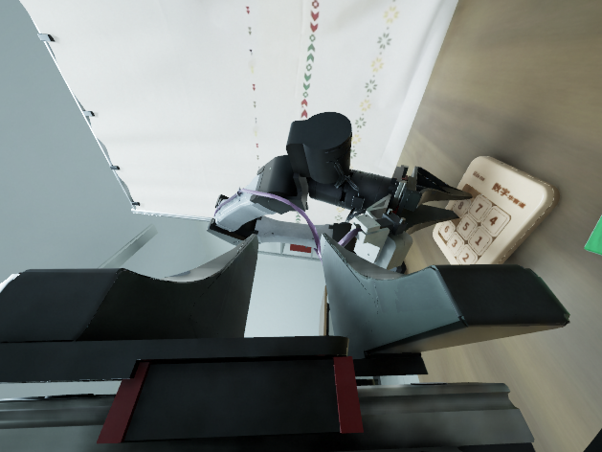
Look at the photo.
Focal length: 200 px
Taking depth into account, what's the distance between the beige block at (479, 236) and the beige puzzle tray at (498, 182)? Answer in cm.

6.3 cm

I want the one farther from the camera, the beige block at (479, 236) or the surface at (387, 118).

The surface at (387, 118)

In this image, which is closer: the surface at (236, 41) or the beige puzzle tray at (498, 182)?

The beige puzzle tray at (498, 182)

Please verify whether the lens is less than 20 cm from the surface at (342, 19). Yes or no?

No

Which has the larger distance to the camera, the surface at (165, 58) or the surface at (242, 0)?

The surface at (165, 58)

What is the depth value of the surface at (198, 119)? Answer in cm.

57.7 cm

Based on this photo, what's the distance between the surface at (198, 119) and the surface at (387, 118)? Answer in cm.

52.0 cm

